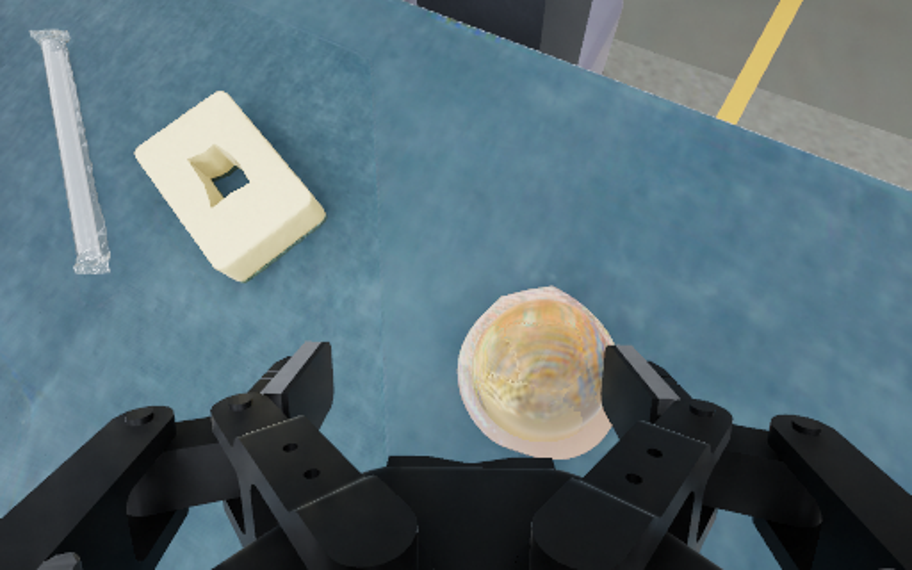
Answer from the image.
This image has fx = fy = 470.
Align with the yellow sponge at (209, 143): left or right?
Left

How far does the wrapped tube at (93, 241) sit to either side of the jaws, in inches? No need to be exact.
Left 9 inches

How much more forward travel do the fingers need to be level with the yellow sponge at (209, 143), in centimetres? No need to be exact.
Around 16 centimetres

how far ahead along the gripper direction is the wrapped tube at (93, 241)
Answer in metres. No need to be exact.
Around 0.16 metres

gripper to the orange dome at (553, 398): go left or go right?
Right

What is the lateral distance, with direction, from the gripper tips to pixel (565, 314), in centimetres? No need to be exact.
Right 5 centimetres

